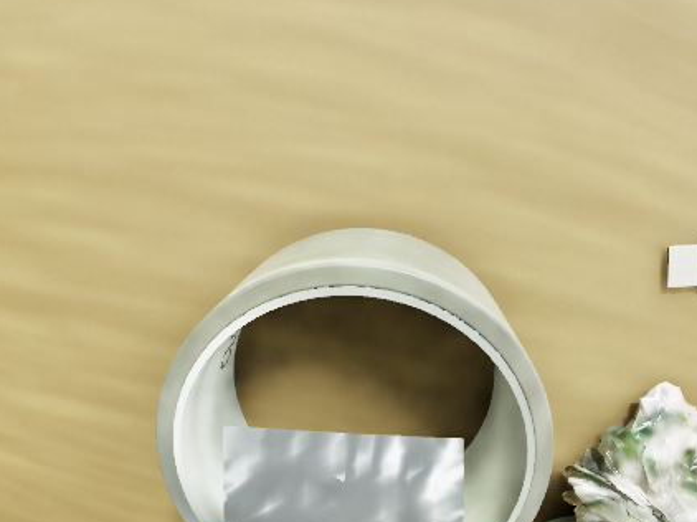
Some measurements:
<question>distance camera the surface at (78, 88)
Answer in m.</question>
<answer>0.152 metres</answer>
<question>distance camera the crumpled wrapper at (686, 501)
Answer in m.</question>
<answer>0.137 metres</answer>
<question>distance camera the surface at (646, 170)
Answer in m.</question>
<answer>0.145 metres</answer>
<question>distance camera the grey tape roll at (199, 422)
Answer in m.</question>
<answer>0.132 metres</answer>
